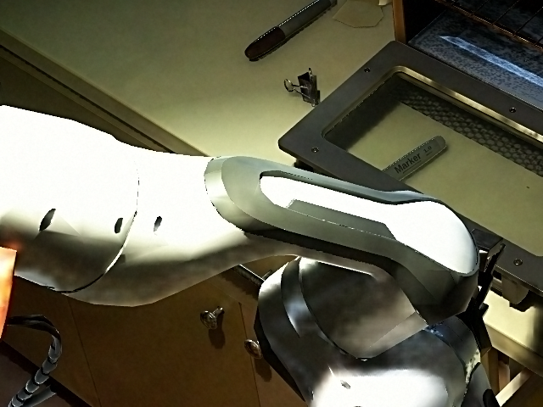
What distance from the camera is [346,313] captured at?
1.310m

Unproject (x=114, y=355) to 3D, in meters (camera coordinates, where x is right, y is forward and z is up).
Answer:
(-0.226, 2.559, -0.219)

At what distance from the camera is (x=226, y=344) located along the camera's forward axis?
88.56 inches

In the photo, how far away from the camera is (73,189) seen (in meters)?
1.119

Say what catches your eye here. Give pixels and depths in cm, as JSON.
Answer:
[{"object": "marker", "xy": [265, 47], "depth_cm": 204.7}, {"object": "binder clip", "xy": [309, 89], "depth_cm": 197.3}]

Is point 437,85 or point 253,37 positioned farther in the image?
point 253,37

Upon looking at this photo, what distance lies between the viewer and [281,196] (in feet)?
3.974

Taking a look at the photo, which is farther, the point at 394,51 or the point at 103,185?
the point at 394,51

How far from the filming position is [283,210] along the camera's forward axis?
3.945 feet

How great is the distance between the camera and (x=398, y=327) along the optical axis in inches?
51.68

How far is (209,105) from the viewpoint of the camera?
201.6 cm

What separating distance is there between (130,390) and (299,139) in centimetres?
85.4

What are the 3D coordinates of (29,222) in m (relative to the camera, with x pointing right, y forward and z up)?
(-0.151, 1.110, -0.012)

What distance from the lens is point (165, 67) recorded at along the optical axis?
207.1 cm

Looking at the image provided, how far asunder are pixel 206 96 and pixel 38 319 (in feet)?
2.938

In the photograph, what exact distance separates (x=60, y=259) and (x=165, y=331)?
123.8 cm

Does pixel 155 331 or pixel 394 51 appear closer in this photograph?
pixel 394 51

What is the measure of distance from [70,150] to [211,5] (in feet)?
3.391
